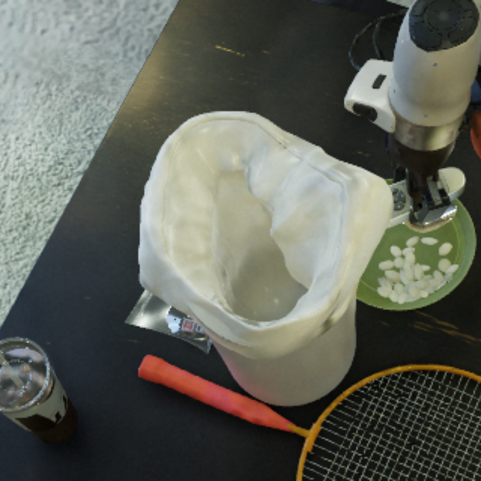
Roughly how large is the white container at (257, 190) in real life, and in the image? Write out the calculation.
Real size ≈ 25.0 cm
Edges: (147, 182), (355, 289)
Size in pixels = √((355 - 147)² + (289 - 182)²) = 234 px
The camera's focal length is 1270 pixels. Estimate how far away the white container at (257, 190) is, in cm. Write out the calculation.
Depth = focal length × real size / size in pixels = 1270 × 25.0 / 234 = 135.7 cm
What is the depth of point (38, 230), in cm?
217.8
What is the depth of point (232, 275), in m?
1.458
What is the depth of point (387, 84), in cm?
138.7
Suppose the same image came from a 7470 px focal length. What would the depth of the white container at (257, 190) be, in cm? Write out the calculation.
Depth = focal length × real size / size in pixels = 7470 × 25.0 / 234 = 798.1 cm
